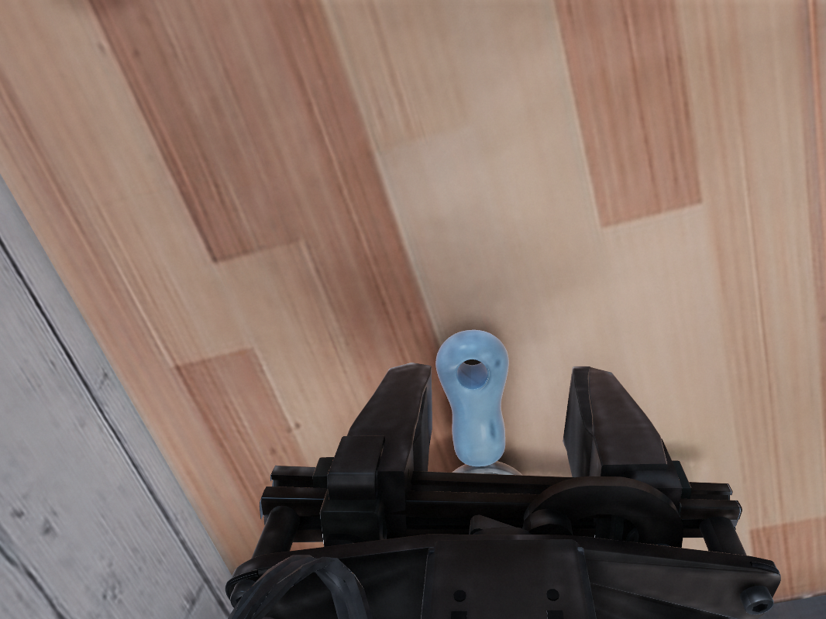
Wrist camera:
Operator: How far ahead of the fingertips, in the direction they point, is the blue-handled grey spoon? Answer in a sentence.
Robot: The along-axis distance from the fingertips to the blue-handled grey spoon works out to 2.0 centimetres.
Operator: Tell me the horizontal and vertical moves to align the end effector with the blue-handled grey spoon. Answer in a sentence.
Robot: Aiming the tool tip at the blue-handled grey spoon without moving forward requires 0.5 centimetres to the left and 2.5 centimetres down.
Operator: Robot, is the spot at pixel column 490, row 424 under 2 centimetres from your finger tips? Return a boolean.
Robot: false
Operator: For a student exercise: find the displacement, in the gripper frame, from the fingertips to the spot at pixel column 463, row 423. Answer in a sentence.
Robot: Getting the fingertips onto the spot at pixel column 463, row 423 requires moving 1.1 centimetres to the left, 2.3 centimetres down and 2.1 centimetres forward.
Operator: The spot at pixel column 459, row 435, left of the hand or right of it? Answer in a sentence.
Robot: To reach the spot at pixel column 459, row 435, the hand has to go left.
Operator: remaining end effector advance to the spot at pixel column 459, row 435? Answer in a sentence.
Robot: Moving straight along its axis, the tool tip reaches the level of the spot at pixel column 459, row 435 after 2.2 centimetres.
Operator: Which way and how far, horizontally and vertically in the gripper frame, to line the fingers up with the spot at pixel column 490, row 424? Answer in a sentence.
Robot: Aligning the claw with the spot at pixel column 490, row 424 in the gripper frame takes 0.2 centimetres to the left and 2.3 centimetres down.
